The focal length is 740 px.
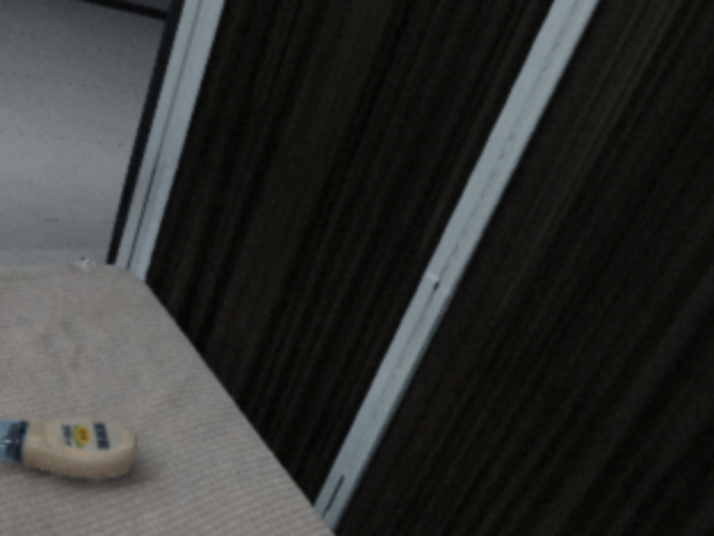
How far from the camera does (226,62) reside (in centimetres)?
126.8

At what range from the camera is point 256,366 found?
1335mm

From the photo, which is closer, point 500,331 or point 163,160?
point 500,331

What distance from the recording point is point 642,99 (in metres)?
0.887

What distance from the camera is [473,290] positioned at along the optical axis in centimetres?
106.7

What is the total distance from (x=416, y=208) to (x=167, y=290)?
0.574 metres

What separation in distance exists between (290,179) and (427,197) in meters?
0.255

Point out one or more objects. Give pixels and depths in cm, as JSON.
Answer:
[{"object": "cream mayonnaise bottle", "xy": [55, 443], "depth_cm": 81.2}]

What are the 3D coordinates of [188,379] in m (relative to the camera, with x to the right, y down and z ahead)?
(-0.242, 0.161, 1.064)

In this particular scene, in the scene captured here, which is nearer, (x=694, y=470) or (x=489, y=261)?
(x=694, y=470)

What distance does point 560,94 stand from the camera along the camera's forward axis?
96.5 cm

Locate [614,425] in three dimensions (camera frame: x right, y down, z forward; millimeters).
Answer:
(321, 196, 916)

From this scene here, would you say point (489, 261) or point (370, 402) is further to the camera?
point (370, 402)

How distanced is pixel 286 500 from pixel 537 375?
1.212 ft

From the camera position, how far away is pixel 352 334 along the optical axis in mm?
1206

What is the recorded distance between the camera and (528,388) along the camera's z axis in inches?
39.53

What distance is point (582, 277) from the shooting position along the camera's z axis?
0.943m

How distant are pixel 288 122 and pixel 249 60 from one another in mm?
127
